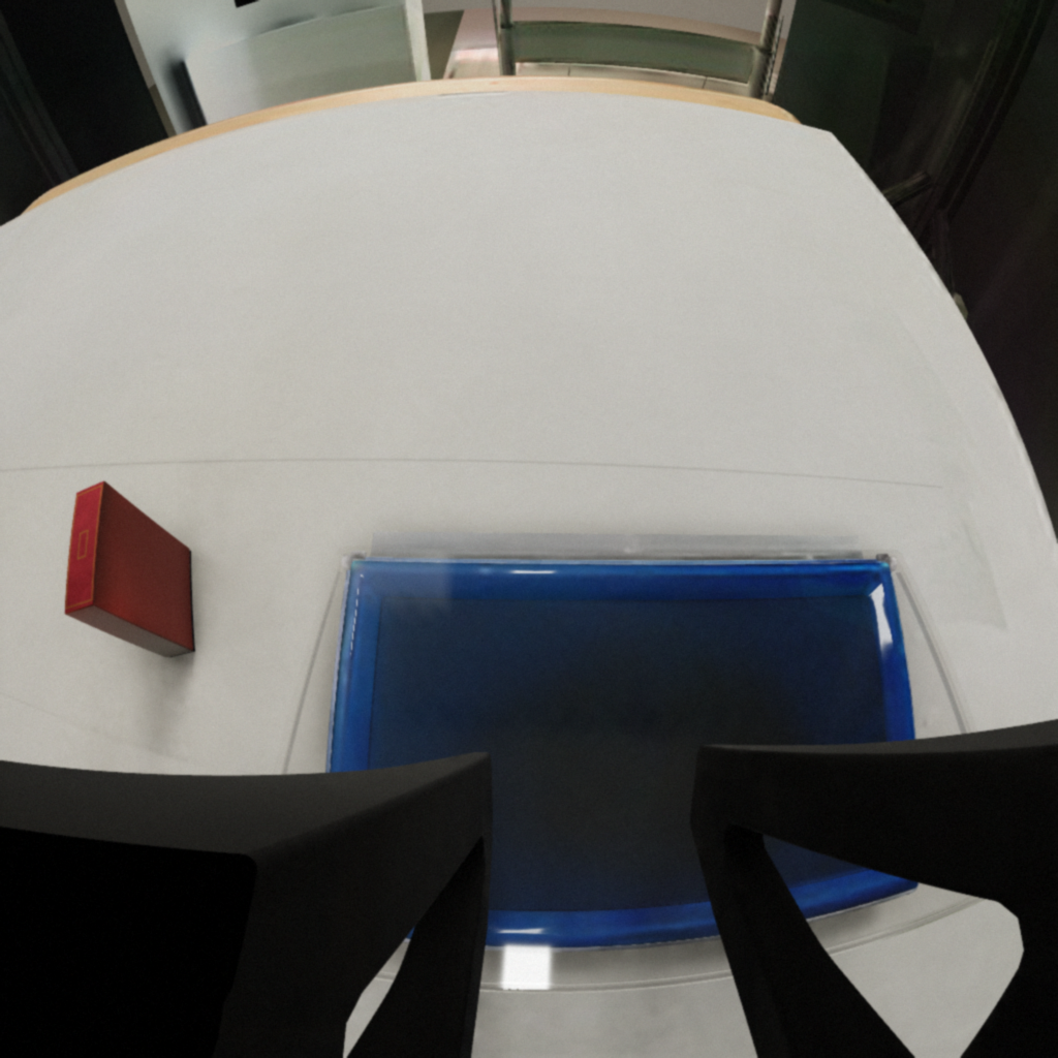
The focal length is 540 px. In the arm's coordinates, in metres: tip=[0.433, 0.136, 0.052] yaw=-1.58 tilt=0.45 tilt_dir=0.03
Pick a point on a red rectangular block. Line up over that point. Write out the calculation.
Red rectangular block: pixel (152, 574)
Going straight down, the gripper lands at: (591, 790)
Gap right in the picture ≈ -0.106 m
Gap up in the picture ≈ 0.042 m
Picture right, in the arm's axes = (cos(yaw), sin(yaw)) = (cos(-1.58), sin(-1.58)) = (-0.009, -1.000)
Picture up, in the arm's axes = (-sin(yaw), cos(yaw)) = (1.000, -0.009)
Move = gap right × picture right + gap up × picture up = -0.106 × (-0.009, -1.000) + 0.042 × (1.000, -0.009) = (0.043, 0.106) m
Goal = tip + move = (0.433, 0.136) + (0.043, 0.106) = (0.476, 0.242) m
Distance to move = √(0.043² + 0.106²) = 0.114 m
Lined up already (within 0.02 m)? 0.114 ≥ 0.02, so no
